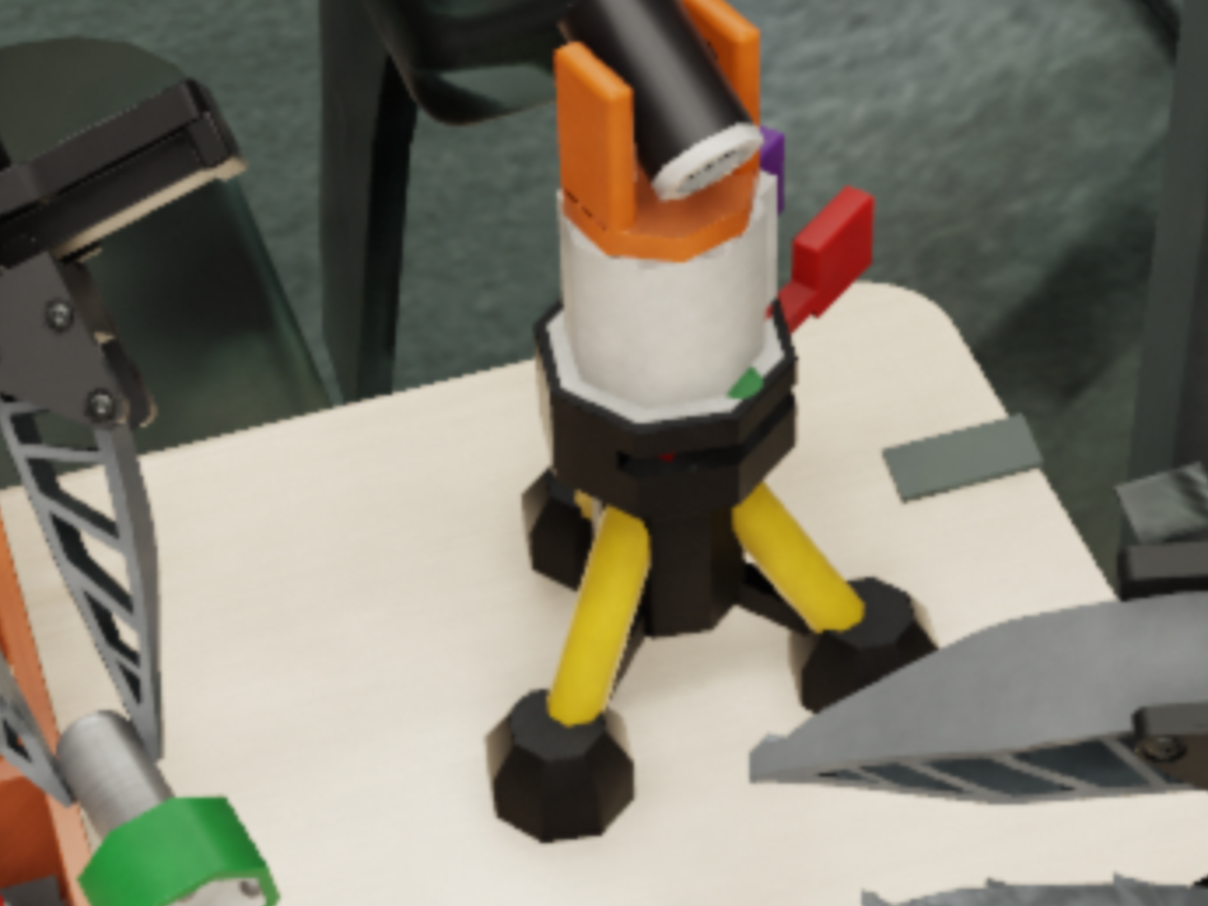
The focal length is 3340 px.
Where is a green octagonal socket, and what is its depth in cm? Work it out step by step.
Position in the image: (197, 883)
Endpoints: (77, 879), (223, 797)
Size in the image = sqrt((223 - 77)^2 + (879 - 797)^2) = 167 px
Real size ≈ 2.9 cm
Distance from the camera = focal length * real size / size in the image = 3340 * 2.9 / 167 = 58.0 cm
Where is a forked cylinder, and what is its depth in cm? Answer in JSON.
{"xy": [691, 197], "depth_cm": 71.3}
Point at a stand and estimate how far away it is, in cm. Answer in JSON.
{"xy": [646, 498], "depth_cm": 75.0}
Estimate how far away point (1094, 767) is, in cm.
49.5
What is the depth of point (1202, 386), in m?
0.94
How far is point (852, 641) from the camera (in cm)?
80.0
